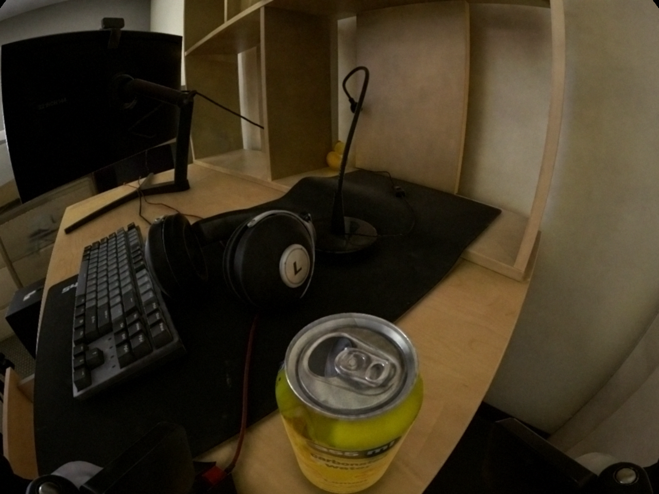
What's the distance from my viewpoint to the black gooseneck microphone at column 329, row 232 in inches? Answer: 16.4 in.
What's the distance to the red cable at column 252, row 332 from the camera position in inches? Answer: 10.6 in.
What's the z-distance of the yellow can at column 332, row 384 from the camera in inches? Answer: 3.8 in.
